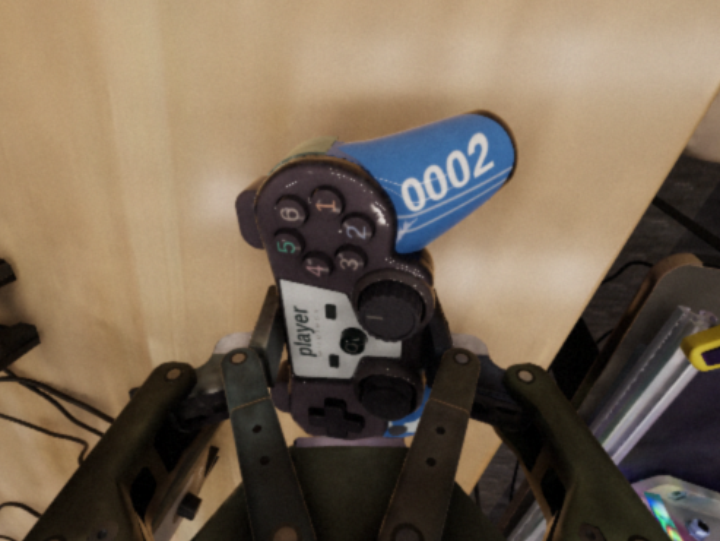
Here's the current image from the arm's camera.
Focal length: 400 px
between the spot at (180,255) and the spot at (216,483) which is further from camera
the spot at (216,483)

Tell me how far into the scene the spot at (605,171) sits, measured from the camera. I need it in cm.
16.2 centimeters

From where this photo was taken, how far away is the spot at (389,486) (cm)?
9.6 centimeters

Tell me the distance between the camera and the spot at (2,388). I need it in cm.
30.0 centimeters

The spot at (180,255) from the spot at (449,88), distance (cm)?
15.6 centimeters

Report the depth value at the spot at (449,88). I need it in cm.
15.2 centimeters

